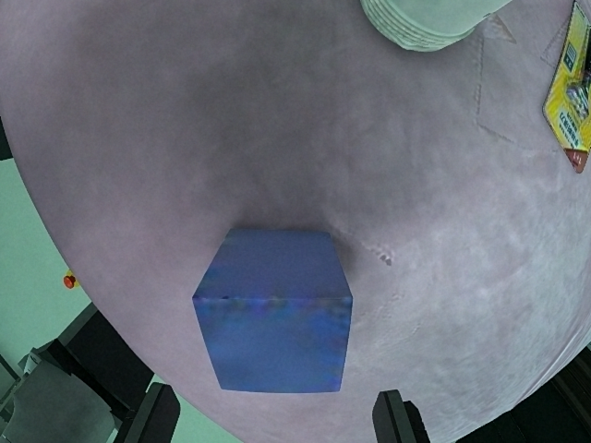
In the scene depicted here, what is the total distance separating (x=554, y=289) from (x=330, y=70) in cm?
34.2

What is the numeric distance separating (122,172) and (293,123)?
12.5 centimetres

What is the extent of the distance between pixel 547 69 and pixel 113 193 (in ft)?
1.232

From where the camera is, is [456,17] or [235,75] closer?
[456,17]

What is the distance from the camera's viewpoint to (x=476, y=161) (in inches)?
6.27

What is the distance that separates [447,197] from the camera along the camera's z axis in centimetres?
16.8

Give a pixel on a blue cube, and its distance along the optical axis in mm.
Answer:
[276, 294], 105 mm

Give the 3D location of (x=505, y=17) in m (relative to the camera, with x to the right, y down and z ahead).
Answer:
(0.168, -0.164, 0.119)

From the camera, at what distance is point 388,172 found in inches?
6.41

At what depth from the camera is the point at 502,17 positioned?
120 mm

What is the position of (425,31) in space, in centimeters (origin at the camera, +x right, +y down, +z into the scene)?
(7.1, -10.4, 10.7)

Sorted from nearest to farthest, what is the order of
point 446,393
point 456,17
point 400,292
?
point 456,17
point 400,292
point 446,393

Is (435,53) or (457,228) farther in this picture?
(457,228)

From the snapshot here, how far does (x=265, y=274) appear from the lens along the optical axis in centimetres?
12.1

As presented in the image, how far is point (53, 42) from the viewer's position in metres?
0.120

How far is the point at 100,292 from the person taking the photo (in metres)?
0.194

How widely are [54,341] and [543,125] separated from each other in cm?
58.3

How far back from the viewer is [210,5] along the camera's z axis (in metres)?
0.126
